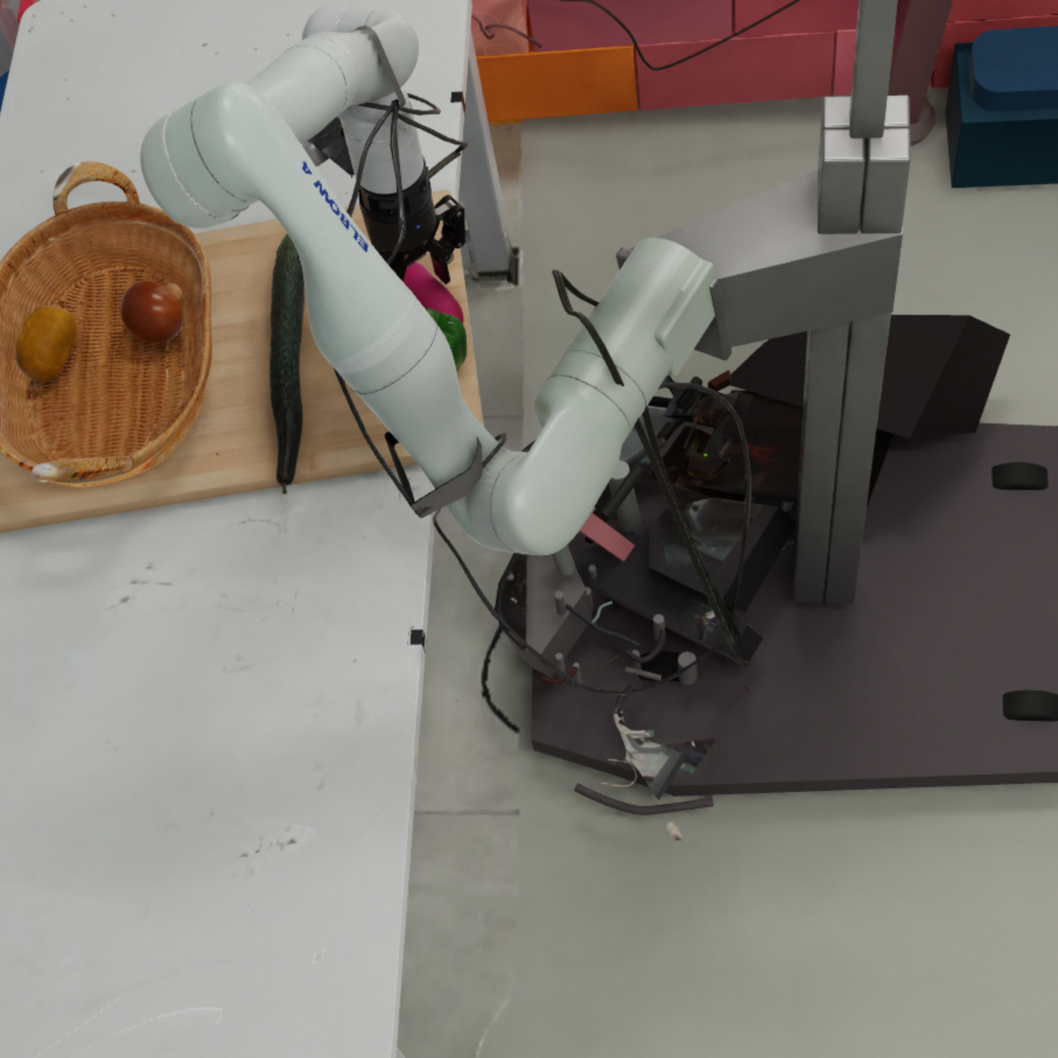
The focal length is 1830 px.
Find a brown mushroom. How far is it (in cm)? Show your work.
Location: (161, 307)
Edges: (120, 312), (182, 312)
Apparent size = 182 - 120 = 62 px
Real size ~ 7.0 cm
Distance from the camera = focal length * real size / apparent size = 1830 * 7.0 / 62 = 206.6 cm
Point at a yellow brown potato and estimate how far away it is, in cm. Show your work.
Location: (46, 354)
Edges: (27, 377), (61, 308)
Apparent size = sqrt((61 - 27)**2 + (377 - 308)**2) = 77 px
Real size ~ 8.8 cm
Distance from the camera = focal length * real size / apparent size = 1830 * 8.8 / 77 = 209.1 cm
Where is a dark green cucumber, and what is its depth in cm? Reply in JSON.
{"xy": [286, 359], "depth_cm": 202.5}
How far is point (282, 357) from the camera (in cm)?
202.7
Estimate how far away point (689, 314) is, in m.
1.704
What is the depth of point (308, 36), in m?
1.629
